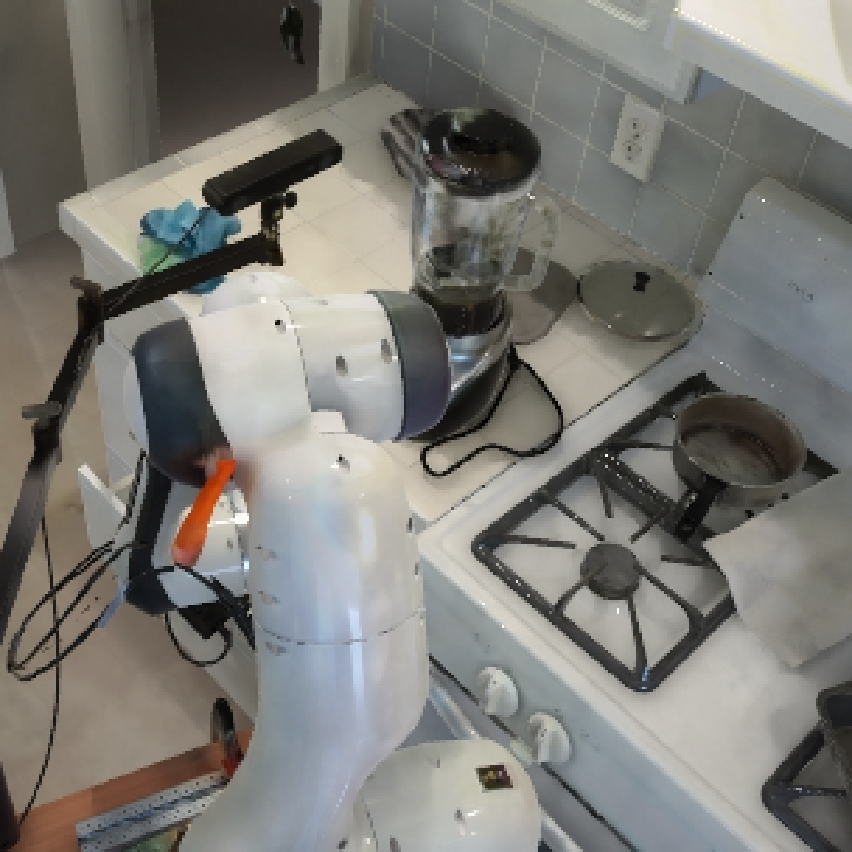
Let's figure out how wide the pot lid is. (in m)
Best guess: 0.16 m.

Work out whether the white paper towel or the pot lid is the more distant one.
I think the pot lid.

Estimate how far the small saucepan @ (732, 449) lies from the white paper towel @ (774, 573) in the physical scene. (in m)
0.18 m or so.

